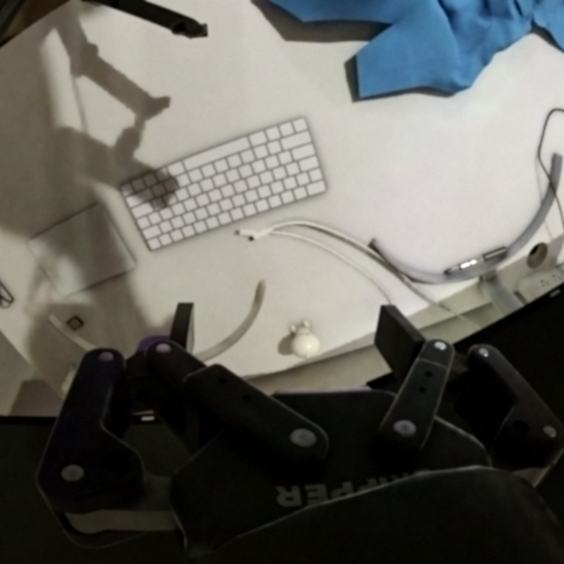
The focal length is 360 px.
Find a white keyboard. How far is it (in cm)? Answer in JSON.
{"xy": [253, 156], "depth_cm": 46.2}
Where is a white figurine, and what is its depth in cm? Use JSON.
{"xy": [299, 344], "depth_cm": 59.2}
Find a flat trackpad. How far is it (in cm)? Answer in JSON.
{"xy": [72, 261], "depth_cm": 54.9}
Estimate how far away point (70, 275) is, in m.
0.564
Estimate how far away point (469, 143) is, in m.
0.440
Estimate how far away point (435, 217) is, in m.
0.513
